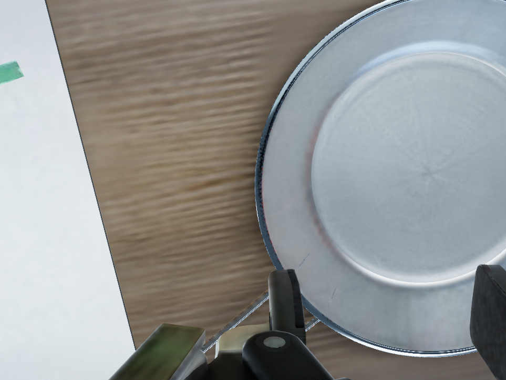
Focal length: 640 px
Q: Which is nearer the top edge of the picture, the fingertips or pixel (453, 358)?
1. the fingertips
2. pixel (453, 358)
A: 1
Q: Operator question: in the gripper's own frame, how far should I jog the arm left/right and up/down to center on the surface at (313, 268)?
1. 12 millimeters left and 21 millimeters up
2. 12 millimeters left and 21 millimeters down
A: 2
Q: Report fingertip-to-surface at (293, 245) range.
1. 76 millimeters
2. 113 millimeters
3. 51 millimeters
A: 1
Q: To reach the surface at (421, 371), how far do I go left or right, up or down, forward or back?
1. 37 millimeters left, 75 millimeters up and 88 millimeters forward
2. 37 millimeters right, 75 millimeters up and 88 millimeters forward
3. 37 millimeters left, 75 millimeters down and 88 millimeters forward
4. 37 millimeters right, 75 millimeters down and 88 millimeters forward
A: 4
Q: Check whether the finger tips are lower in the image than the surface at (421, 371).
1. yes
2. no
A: 2
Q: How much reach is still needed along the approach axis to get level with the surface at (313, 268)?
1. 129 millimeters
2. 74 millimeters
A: 2
